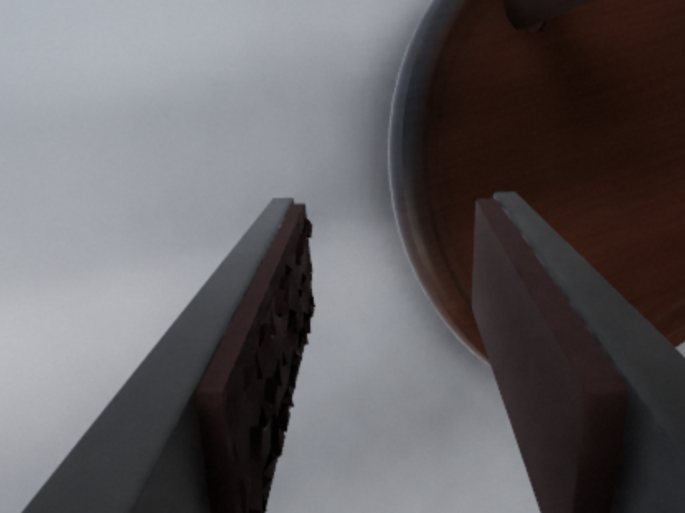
depth of the surface at [380, 495]: 0.183 m.
farther from viewpoint the surface at [38, 231] vs the surface at [566, 139]: The surface at [566, 139].
the surface at [606, 38] camera distance: 0.172 m.
camera range to the surface at [88, 353]: 0.153 m.
